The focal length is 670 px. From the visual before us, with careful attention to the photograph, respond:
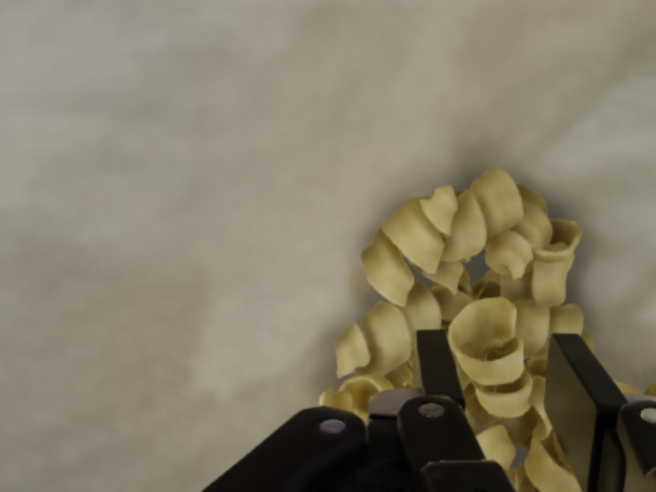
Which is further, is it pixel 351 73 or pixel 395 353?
pixel 395 353

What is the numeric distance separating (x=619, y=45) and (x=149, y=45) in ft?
0.438

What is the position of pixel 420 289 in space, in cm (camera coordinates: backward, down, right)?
(-20.4, 1.3, 2.8)

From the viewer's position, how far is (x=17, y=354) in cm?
11.9

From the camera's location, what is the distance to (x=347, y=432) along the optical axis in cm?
11.3

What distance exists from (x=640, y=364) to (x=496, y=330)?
0.181ft

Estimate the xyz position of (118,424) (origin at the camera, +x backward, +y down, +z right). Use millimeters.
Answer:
(-145, 38, -45)

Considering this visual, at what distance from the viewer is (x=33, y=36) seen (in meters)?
0.087

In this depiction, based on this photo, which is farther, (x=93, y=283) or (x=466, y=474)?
(x=93, y=283)

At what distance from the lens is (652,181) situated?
0.201 metres

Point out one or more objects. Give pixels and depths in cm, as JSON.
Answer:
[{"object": "dry pasta", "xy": [507, 405], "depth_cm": 19.5}]

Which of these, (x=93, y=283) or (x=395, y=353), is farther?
(x=395, y=353)

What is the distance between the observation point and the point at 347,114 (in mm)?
156

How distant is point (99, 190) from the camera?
0.116 metres

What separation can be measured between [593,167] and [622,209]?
1.6 centimetres

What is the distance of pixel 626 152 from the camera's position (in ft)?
0.659

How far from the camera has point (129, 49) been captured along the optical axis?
100mm

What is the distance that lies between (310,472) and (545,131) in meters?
0.140
